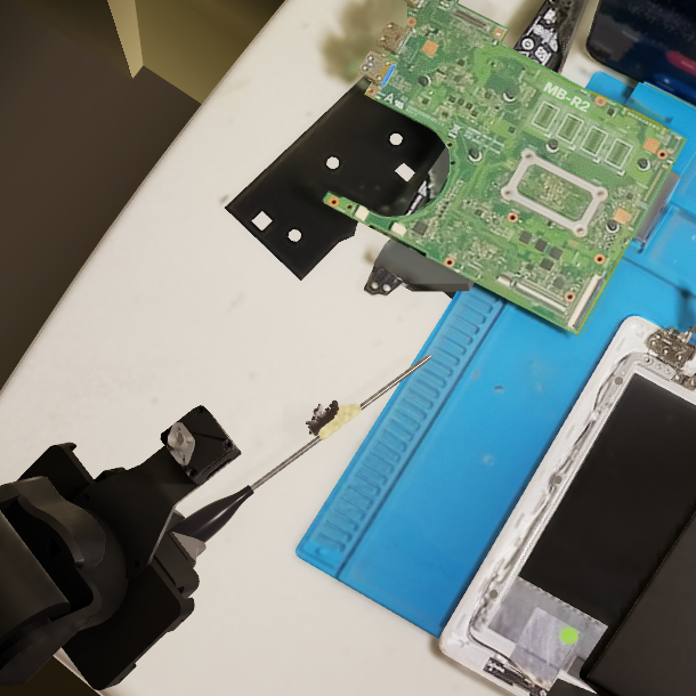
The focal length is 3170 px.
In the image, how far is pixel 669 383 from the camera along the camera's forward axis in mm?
1595

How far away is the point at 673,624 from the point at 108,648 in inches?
12.32

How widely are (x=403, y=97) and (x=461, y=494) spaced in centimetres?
20.6

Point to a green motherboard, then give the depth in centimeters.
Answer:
(525, 194), 160.4 centimeters

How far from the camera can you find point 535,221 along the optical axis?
1.601 metres

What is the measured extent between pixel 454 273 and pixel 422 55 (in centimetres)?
11.5

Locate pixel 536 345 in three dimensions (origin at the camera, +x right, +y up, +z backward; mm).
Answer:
(95, 1, -1605)

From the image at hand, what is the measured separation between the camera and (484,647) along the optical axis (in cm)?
156.2

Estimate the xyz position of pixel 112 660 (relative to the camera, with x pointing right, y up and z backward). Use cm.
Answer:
(-11.0, -14.5, -147.5)

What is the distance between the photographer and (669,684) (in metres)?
1.271

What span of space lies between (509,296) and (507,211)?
4.4 centimetres

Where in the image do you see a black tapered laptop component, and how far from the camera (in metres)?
[550,23], 1.640 metres

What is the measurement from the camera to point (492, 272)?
1.595m

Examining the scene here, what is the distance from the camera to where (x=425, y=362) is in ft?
5.194

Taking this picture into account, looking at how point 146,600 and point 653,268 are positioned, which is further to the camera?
point 653,268

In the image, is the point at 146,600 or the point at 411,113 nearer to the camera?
the point at 146,600

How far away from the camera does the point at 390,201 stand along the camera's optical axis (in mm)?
1630

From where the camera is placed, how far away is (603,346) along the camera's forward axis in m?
1.603

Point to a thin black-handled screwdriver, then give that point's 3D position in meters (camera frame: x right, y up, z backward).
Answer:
[201,528], at (-0.072, -0.089, -1.561)

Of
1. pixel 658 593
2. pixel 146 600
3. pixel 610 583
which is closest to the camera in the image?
pixel 658 593
